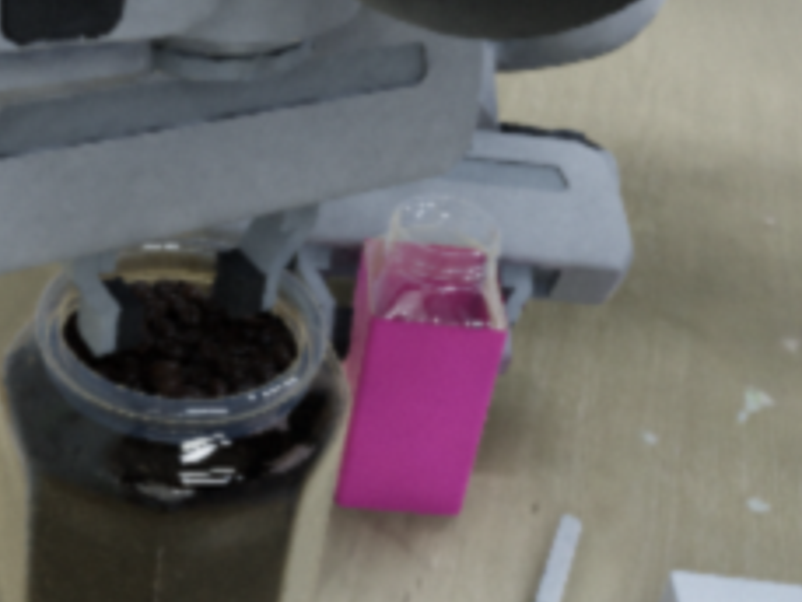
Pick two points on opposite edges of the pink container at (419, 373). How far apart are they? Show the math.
Physical size ≈ 13.7 cm
Edges: (394, 510), (452, 196)
Apparent size = √((452 − 394)² + (510 − 196)²) = 319 px
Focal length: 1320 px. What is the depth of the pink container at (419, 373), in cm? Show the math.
Distance = focal length × physical size ÷ apparent size = 1320 × 13.7 ÷ 319 = 56.7 cm
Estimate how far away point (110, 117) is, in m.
0.36
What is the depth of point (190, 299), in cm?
45.9
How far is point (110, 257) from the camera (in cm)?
39.2
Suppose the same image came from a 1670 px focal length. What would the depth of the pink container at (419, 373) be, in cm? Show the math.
Distance = focal length × physical size ÷ apparent size = 1670 × 13.7 ÷ 319 = 71.7 cm
